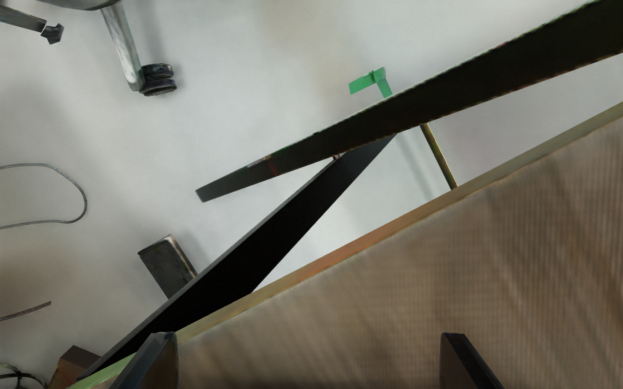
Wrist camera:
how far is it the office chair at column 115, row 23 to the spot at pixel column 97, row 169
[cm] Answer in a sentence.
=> A straight line from the office chair at column 115, row 23 to the spot at pixel column 97, row 169 would be 31.7 cm long.
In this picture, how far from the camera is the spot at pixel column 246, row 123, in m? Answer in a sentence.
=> The z-distance from the camera to the spot at pixel column 246, row 123 is 0.841 m.
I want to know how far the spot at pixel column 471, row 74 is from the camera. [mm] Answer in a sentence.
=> The distance from the camera to the spot at pixel column 471, row 74 is 273 mm.
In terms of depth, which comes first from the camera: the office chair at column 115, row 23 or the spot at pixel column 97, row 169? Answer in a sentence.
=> Comparing the office chair at column 115, row 23 and the spot at pixel column 97, row 169, the smaller distance from the camera belongs to the office chair at column 115, row 23.
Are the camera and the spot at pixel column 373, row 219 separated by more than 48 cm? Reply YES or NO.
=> YES
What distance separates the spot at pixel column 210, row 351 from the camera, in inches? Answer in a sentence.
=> Relative to the camera, the spot at pixel column 210, row 351 sits at a depth of 6.2 in.
